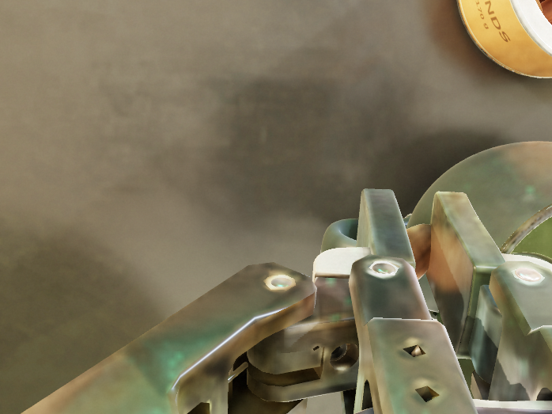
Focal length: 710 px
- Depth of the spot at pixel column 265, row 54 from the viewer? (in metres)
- The depth is 0.310 metres.
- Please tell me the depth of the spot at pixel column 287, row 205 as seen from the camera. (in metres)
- Depth: 0.321 metres.
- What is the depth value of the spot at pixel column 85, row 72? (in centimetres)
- Roughly 30.8 centimetres from the viewpoint.
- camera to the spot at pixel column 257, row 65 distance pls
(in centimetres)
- Estimated at 31.0 centimetres.
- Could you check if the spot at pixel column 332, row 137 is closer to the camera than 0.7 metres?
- Yes.
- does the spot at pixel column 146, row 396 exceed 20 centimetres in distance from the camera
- No.
